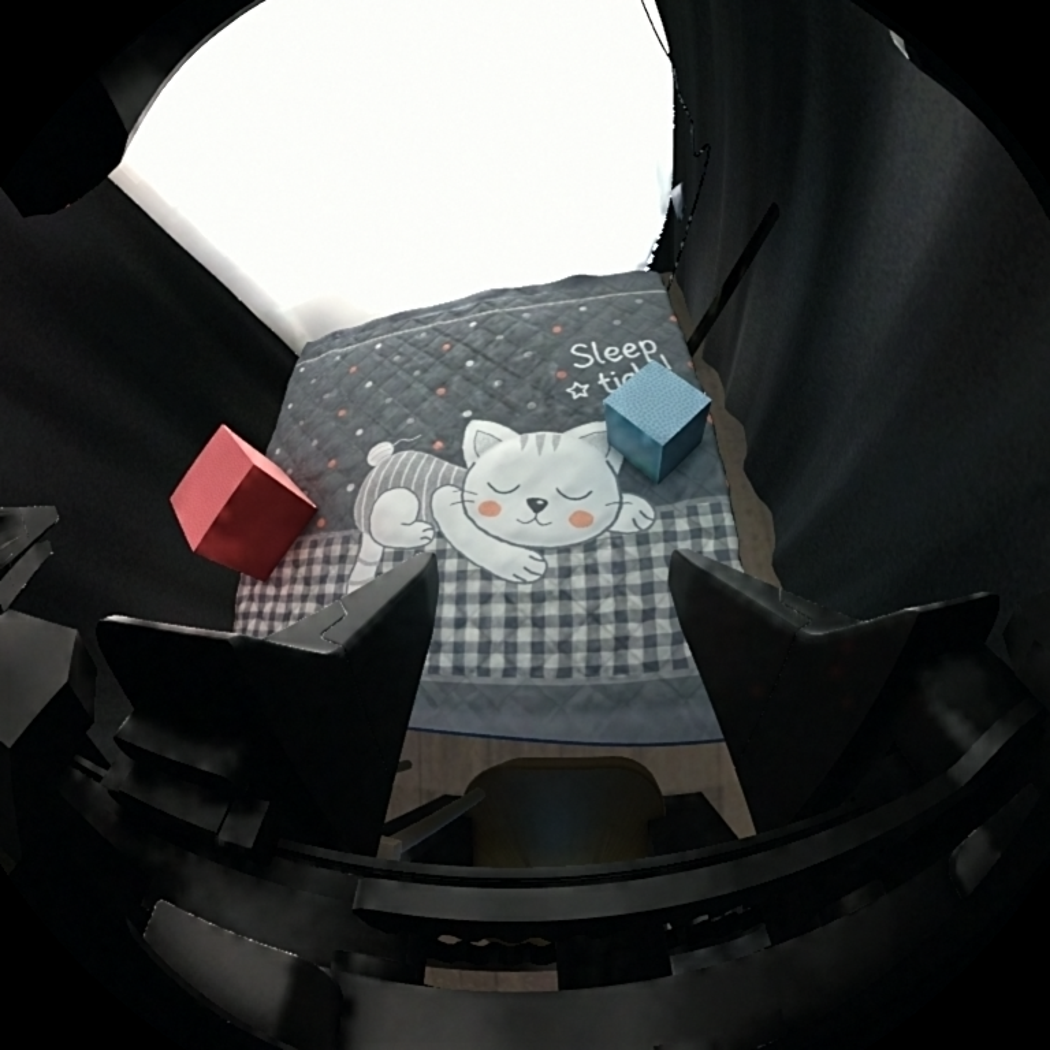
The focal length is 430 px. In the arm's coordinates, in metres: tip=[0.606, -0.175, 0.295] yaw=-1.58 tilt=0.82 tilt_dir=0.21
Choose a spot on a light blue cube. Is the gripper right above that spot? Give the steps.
Light blue cube: at (639, 409)
Going straight down, the gripper lands at: (598, 648)
Offset right in the image ≈ 0.046 m
Offset up in the image ≈ 0.162 m
Image right, in the arm's axes = (cos(yaw), sin(yaw)) = (cos(-1.58), sin(-1.58)) = (-0.009, -1.000)
Image up, in the arm's axes = (-sin(yaw), cos(yaw)) = (1.000, -0.009)
Move = offset right × image right + offset up × image up = 0.046 × (-0.009, -1.000) + 0.162 × (1.000, -0.009) = (0.162, -0.047) m
New position = tip + move = (0.606, -0.175) + (0.162, -0.047) = (0.768, -0.222) m
Length of the move = √(0.162² + (-0.047)²) = 0.169 m
Lined up (within 0.02 m)? 0.169 ≥ 0.02, so no
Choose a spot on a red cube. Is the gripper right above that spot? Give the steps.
Red cube: at (220, 513)
Going straight down, the gripper lands at: (598, 648)
Offset right in the image ≈ -0.306 m
Offset up in the image ≈ 0.100 m
Image right, in the arm's axes = (cos(yaw), sin(yaw)) = (cos(-1.58), sin(-1.58)) = (-0.009, -1.000)
Image up, in the arm's axes = (-sin(yaw), cos(yaw)) = (1.000, -0.009)
Move = offset right × image right + offset up × image up = -0.306 × (-0.009, -1.000) + 0.100 × (1.000, -0.009) = (0.103, 0.305) m
New position = tip + move = (0.606, -0.175) + (0.103, 0.305) = (0.709, 0.130) m
Length of the move = √(0.103² + 0.305²) = 0.322 m
Lined up (within 0.02 m)? 0.322 ≥ 0.02, so no
